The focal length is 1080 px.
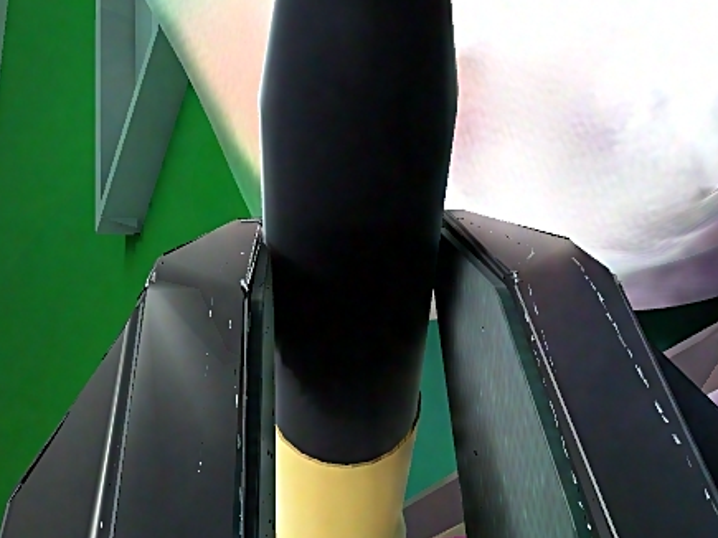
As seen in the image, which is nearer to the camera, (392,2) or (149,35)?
(392,2)

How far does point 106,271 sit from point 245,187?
16.24 inches

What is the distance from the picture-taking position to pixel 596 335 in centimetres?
6.9

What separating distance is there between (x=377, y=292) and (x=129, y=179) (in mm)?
639

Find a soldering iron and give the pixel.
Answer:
(390,40)

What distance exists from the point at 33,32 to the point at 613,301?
109.8 cm

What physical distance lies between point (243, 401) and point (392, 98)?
0.024 meters

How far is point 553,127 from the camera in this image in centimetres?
25.4

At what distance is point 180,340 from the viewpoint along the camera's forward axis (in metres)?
0.068

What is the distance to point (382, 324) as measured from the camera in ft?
0.312

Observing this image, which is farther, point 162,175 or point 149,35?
point 149,35

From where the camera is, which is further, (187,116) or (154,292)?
(187,116)

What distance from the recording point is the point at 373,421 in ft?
0.359

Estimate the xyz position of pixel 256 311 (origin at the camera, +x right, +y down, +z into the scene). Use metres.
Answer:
(-0.007, 0.003, 0.073)

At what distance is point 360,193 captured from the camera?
0.080m

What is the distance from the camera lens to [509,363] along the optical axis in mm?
72

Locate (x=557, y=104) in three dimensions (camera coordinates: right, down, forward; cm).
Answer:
(4.5, -3.8, 25.1)

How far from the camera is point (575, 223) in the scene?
253mm
